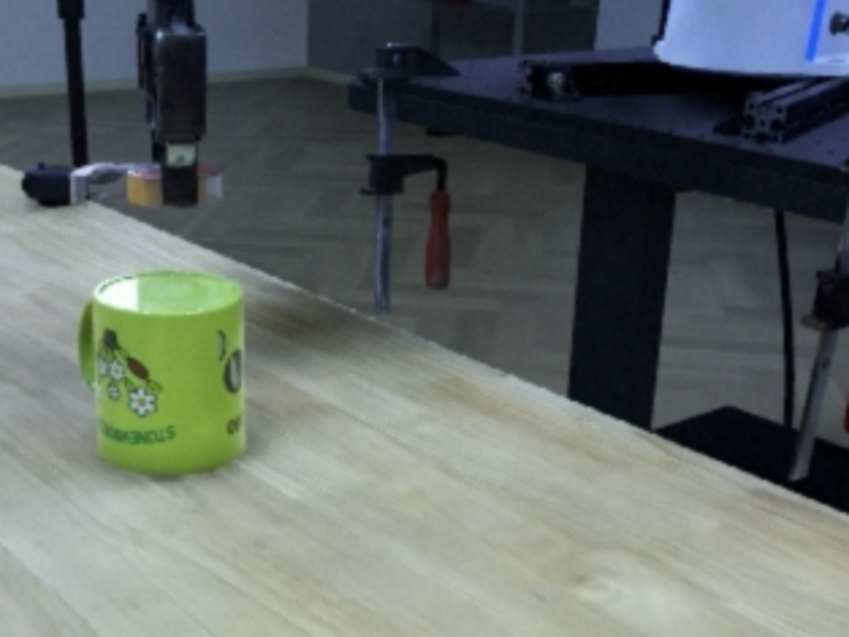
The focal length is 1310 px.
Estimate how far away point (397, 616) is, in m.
0.602
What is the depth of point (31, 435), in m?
0.785
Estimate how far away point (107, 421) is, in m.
0.737
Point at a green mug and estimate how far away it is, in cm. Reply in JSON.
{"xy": [183, 337], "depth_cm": 70.3}
